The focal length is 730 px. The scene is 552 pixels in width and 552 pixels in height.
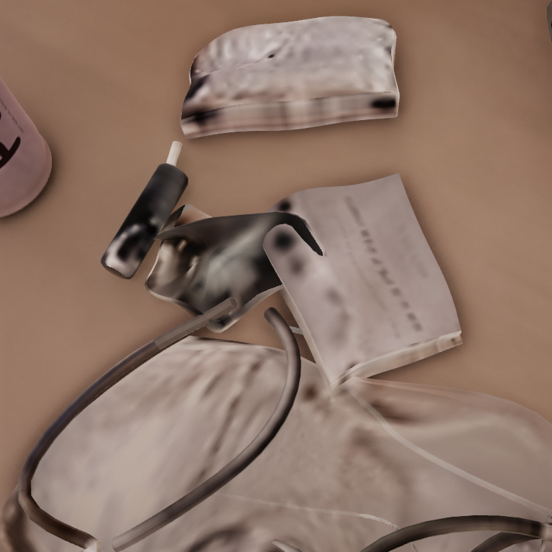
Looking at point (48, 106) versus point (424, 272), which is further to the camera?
point (48, 106)

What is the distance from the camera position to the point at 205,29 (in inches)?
18.05

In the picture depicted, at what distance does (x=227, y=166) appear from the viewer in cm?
41.8

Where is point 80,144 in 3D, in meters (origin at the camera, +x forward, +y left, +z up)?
(0.434, 0.116, 0.078)

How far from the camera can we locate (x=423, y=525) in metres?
0.29

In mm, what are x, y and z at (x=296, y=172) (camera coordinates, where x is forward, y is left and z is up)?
(412, -12, 59)

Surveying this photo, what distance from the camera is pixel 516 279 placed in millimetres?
375

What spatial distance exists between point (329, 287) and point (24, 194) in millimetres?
186

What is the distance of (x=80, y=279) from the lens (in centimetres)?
40.0

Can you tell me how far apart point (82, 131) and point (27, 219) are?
0.209 ft

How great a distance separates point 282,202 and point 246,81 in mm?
76

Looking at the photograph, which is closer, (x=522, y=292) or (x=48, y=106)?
(x=522, y=292)

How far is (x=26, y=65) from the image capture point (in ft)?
1.52

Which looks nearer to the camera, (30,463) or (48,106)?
(30,463)

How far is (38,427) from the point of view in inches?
14.58

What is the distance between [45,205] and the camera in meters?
0.42

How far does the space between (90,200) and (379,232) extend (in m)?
0.17
